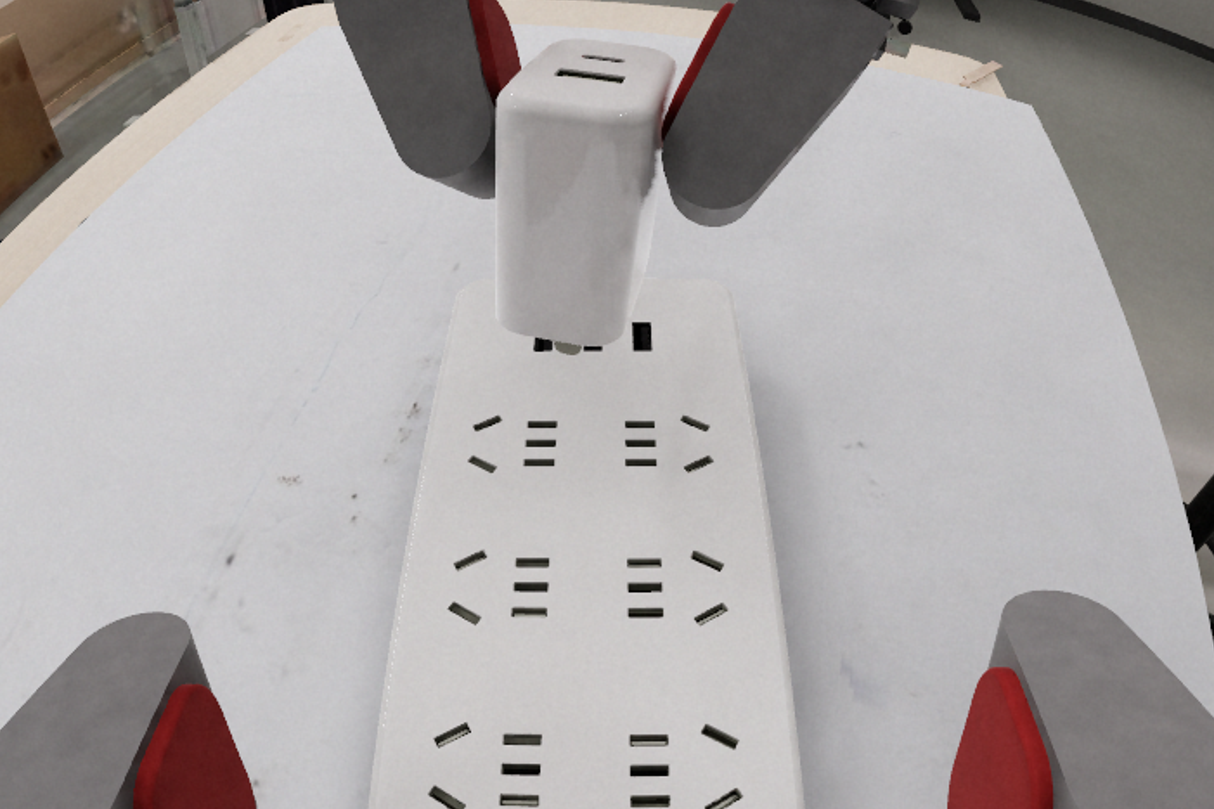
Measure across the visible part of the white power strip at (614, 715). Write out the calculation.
True size ≈ 8.5 cm
Edges: (379, 718), (794, 714)
Size in the image = √((794 - 379)² + (718 - 714)²) = 415 px
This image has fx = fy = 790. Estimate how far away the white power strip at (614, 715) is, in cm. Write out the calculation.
Distance from the camera = focal length · true size / size in the image = 790 · 8.5 / 415 = 16.2 cm
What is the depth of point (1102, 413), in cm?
24.9
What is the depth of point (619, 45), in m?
0.148
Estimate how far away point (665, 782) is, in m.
0.146
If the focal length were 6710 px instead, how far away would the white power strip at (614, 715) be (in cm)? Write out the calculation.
Distance from the camera = focal length · true size / size in the image = 6710 · 8.5 / 415 = 137.4 cm
